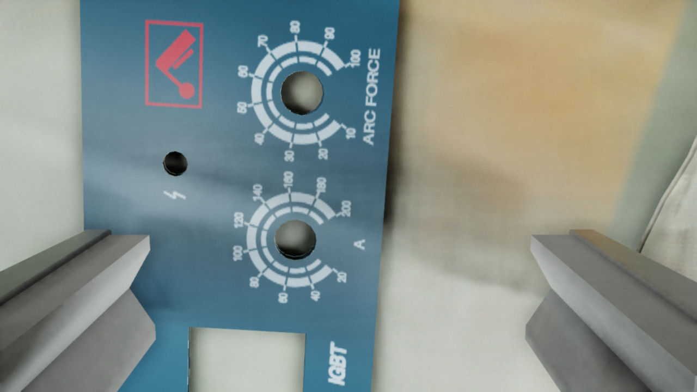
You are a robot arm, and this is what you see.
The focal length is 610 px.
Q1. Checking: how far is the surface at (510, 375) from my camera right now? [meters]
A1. Close to 0.137 m.

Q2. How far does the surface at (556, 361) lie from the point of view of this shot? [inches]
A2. Depth: 4.0 in.

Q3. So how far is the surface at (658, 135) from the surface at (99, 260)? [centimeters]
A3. Looks like 11.2 cm.

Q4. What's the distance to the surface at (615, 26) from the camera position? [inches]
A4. Maybe 4.9 in.

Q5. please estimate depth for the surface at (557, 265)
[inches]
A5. Estimated at 3.9 in.

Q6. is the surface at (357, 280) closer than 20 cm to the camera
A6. yes

